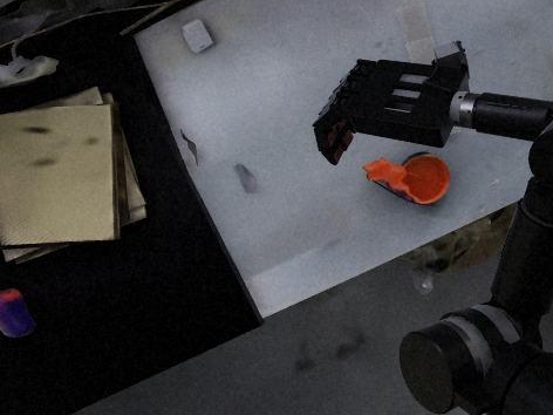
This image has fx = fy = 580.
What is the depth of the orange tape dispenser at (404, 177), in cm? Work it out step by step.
Physical size ~ 8.5 cm
Edges: (396, 195), (417, 152)
Size in pixels = sqrt((417 - 396)**2 + (195 - 152)**2) = 48 px
Depth = focal length * physical size / size in pixels = 580 * 8.5 / 48 = 102.7 cm
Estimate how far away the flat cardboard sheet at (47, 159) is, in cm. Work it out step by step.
Physical size ~ 24.4 cm
Edges: (45, 108), (52, 242)
Size in pixels = sqrt((52 - 45)**2 + (242 - 108)**2) = 134 px
Depth = focal length * physical size / size in pixels = 580 * 24.4 / 134 = 105.6 cm
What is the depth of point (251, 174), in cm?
110.6
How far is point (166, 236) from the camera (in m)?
1.085
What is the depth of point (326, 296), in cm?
187.2
